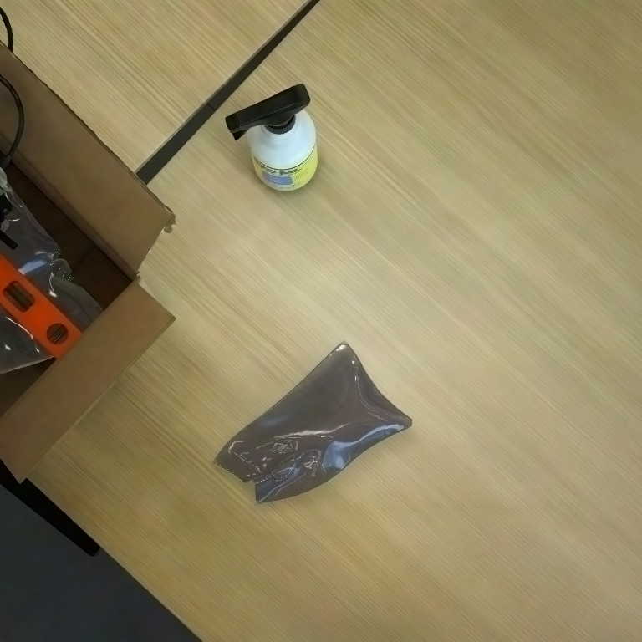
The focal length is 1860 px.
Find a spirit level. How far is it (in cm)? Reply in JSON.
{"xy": [43, 323], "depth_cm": 185.6}
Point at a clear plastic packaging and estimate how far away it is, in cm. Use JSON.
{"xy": [280, 445], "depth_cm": 189.2}
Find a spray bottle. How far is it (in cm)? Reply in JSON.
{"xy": [288, 166], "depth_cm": 186.1}
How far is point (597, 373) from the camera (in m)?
1.95
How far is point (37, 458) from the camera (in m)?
1.61
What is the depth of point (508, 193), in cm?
197.7
